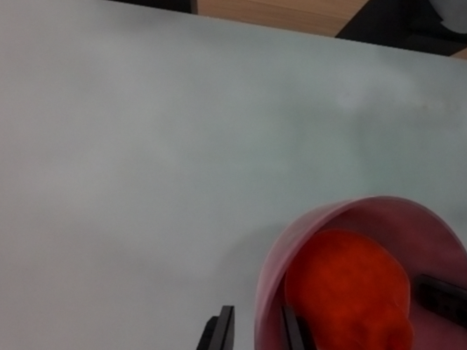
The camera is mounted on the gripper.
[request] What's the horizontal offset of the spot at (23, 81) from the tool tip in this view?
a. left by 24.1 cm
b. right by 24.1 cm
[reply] a. left by 24.1 cm
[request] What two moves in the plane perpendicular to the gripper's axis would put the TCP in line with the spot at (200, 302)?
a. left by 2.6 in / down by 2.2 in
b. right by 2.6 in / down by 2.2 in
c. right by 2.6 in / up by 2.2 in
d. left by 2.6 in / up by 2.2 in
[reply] a. left by 2.6 in / down by 2.2 in
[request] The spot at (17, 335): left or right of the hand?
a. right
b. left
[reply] b. left
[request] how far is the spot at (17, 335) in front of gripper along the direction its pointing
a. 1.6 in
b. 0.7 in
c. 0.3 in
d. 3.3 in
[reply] d. 3.3 in
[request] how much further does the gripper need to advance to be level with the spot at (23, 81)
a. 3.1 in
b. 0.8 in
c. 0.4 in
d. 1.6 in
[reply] a. 3.1 in
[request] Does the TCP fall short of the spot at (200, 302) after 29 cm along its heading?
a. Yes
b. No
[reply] b. No
